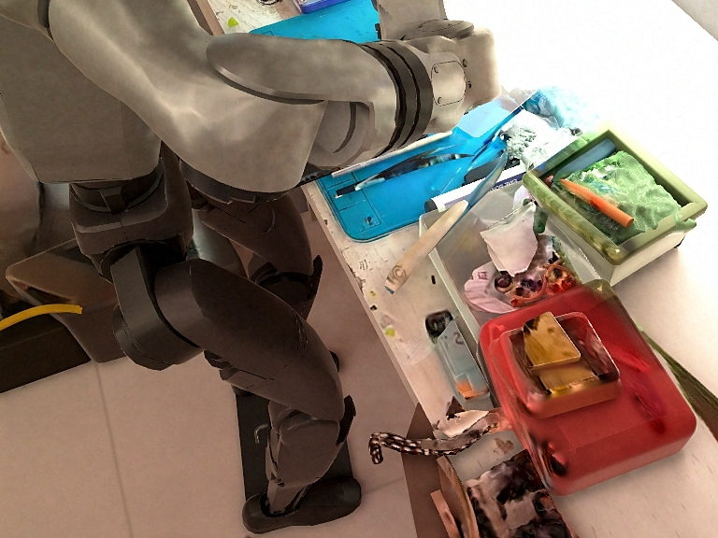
> Find the depth of the red plastic case at (x=546, y=389). (Unit: cm)
48.9 centimetres
> What's the z-distance of the green bin at (x=622, y=231) from the camera? (Unit: cm)
54.2 centimetres
> I'd like to know the distance between the black tweezers at (x=406, y=168) and point (x=458, y=332). (Unit: cm)
17.0 centimetres
> Distance, the green bin at (x=622, y=231) to the red plastic case at (x=546, y=389)? (Unit: cm)
13.4 centimetres
> Let me know the depth of point (x=458, y=332). (Unit: cm)
56.6 centimetres
> Report the depth value at the black tweezers at (x=406, y=168). (Unit: cm)
66.6 centimetres
